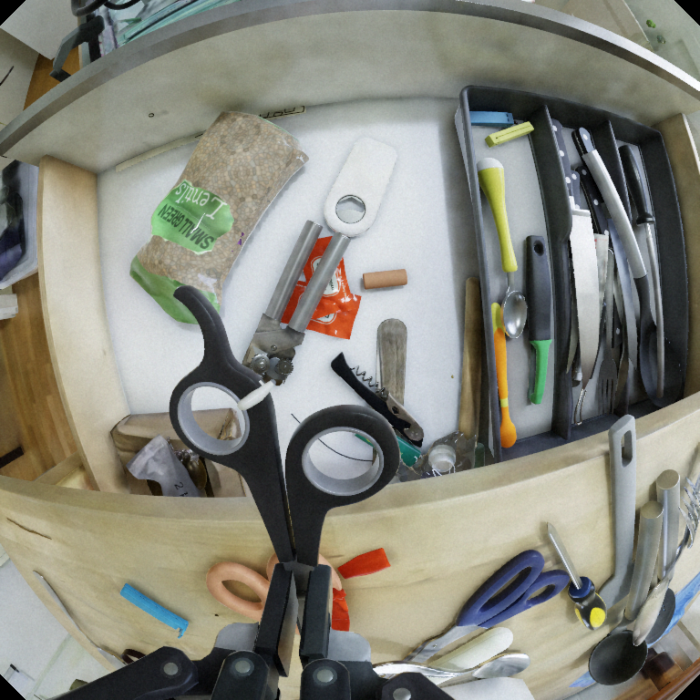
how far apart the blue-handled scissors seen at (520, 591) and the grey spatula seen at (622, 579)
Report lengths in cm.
Roughly 14.0 cm in a straight line.
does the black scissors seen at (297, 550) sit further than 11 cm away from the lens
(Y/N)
N
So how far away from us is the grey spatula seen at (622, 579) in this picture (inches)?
Looks like 6.8 in.
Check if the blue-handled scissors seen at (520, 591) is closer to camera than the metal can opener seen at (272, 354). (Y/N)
Y
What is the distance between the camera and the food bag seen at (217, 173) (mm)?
Looks like 242 mm.
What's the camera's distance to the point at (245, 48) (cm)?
17.0 cm or so.
